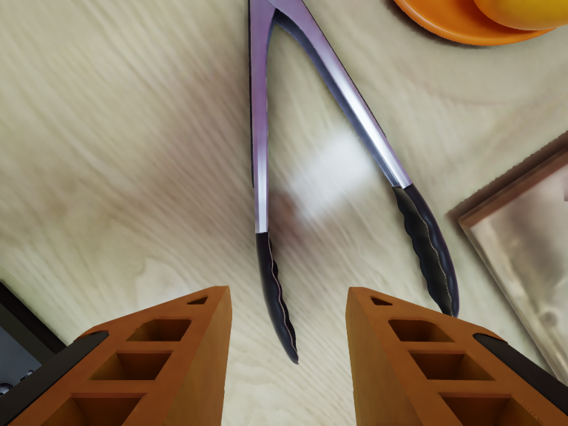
Question: What is the depth value of the surface at <97, 29>?
(1) 78.4 cm
(2) 16.4 cm
(3) 35.9 cm
Answer: 2

Question: At what distance from the camera does the surface at <428, 301> appear?
(1) 12.8 cm
(2) 53.2 cm
(3) 20.6 cm
(4) 33.1 cm
Answer: 3

Question: Camera-to-surface at <346, 202> range?
(1) 18.8 cm
(2) 9.6 cm
(3) 13.4 cm
Answer: 1

